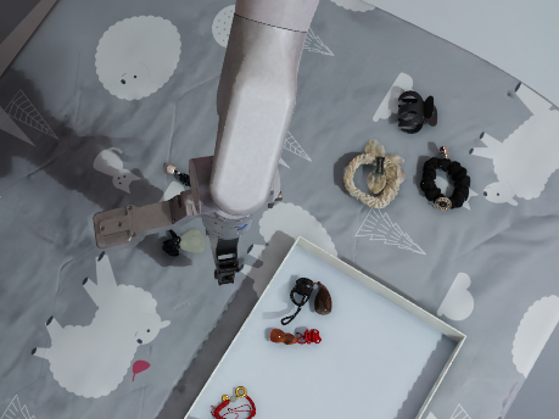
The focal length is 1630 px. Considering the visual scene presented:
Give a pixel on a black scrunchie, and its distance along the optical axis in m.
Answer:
(446, 166), 2.064 m

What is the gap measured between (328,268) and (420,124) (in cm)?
22.6

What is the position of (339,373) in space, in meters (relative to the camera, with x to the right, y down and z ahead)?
(0.072, 0.199, 1.979)

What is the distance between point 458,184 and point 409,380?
0.259m

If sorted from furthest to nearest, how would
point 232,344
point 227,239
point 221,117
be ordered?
1. point 232,344
2. point 227,239
3. point 221,117

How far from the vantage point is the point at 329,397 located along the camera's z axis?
1968mm

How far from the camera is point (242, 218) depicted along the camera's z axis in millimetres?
1733

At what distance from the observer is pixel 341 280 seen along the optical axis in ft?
6.611

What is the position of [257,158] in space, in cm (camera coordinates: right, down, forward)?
(-2.2, -5.1, 163.6)

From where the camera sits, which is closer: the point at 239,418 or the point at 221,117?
the point at 221,117

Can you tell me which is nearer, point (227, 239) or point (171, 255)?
point (227, 239)

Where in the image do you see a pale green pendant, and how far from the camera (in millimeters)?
(188, 240), 2001 millimeters

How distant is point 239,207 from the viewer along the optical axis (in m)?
1.644

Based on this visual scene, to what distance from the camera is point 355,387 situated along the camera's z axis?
77.79 inches

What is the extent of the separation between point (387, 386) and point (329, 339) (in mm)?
91

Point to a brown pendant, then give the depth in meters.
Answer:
(302, 288), 1.986 meters

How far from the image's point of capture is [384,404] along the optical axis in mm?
1974

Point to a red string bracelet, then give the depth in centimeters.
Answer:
(241,392), 195.2 centimeters

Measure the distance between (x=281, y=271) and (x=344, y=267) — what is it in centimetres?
7.7

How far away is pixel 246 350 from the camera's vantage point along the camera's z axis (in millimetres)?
1974

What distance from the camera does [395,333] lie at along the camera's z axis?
2003 millimetres
